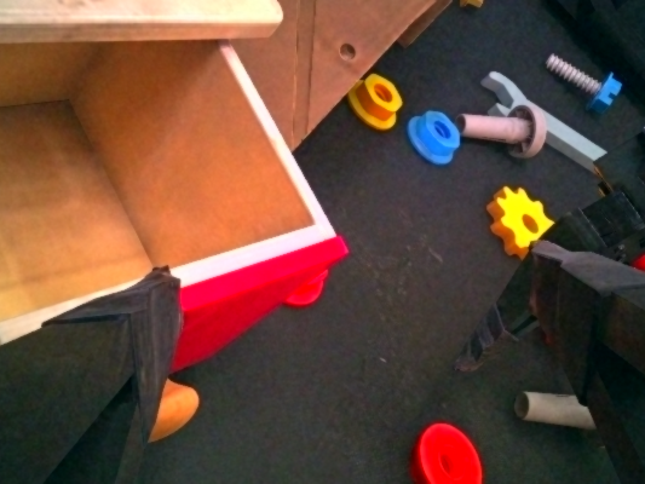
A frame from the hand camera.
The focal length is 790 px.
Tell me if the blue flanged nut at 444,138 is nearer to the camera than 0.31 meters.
No
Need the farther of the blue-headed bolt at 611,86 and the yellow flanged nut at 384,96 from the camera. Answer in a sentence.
The blue-headed bolt is further.
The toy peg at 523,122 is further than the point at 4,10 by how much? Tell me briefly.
About 0.318 meters further away.
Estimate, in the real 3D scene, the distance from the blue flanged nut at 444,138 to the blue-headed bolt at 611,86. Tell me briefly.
0.221 meters
